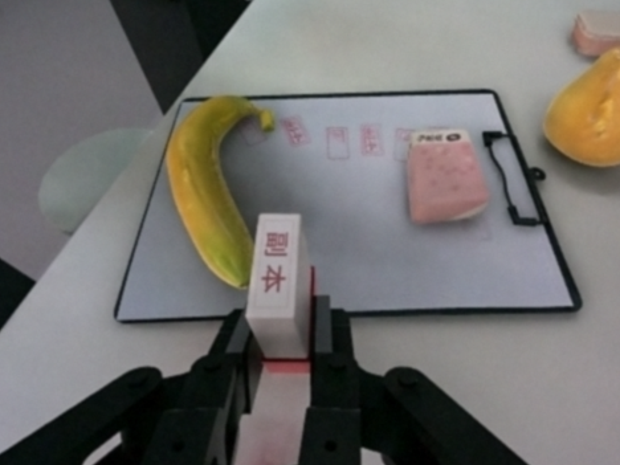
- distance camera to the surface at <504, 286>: 257 mm
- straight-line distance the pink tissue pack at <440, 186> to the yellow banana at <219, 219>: 156 mm
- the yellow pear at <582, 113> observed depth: 276 mm
